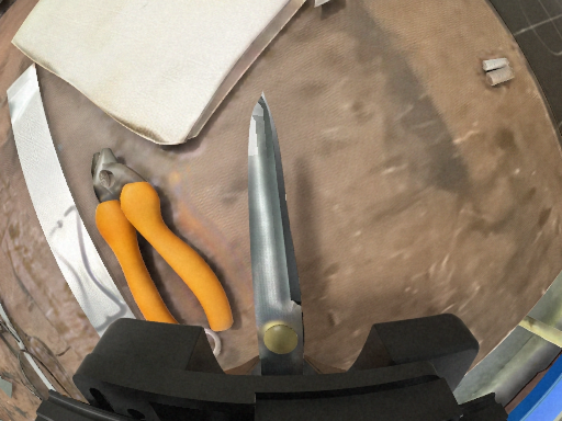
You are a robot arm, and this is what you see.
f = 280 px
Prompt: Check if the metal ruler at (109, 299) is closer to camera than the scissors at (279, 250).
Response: no

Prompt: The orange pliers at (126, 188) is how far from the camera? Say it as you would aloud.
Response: one hundred fifty-six millimetres

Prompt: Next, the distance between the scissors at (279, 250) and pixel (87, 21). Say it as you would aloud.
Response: two hundred thirty-six millimetres

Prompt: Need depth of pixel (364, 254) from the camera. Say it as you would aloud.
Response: one hundred eighty-eight millimetres

